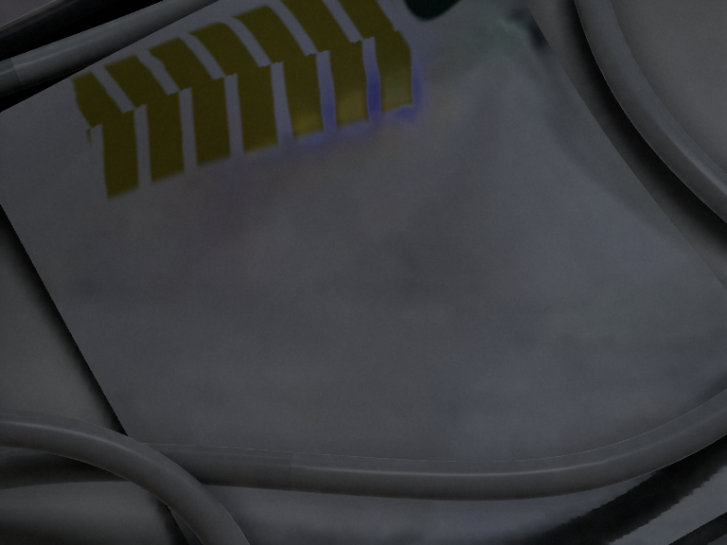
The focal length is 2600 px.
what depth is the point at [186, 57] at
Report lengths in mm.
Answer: Approximately 549mm
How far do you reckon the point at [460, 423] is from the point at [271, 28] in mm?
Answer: Approximately 95mm
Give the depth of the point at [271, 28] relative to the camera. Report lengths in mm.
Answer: Approximately 551mm
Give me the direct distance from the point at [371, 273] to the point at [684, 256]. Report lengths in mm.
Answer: Approximately 65mm
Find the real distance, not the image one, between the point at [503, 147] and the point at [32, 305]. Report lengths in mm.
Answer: Approximately 105mm
